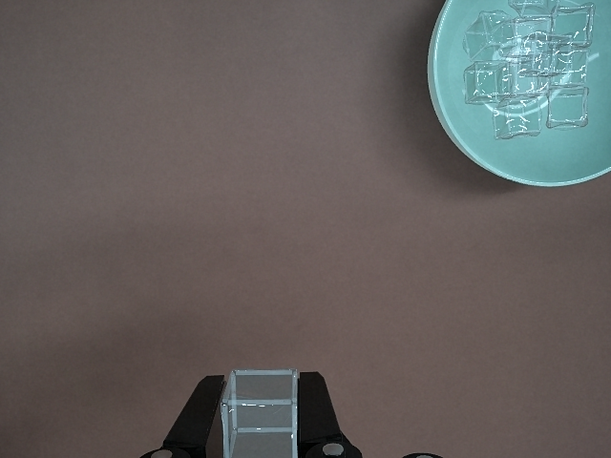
The surface at x=118, y=196 sits 361 millimeters from the camera.
By my estimate, the ice cube seen at x=527, y=118 is 325 millimeters from the camera.
Relative to the camera, the surface at x=347, y=155 sits at a depth of 360 millimeters.
The depth of the surface at x=59, y=261 is 368 millimeters.
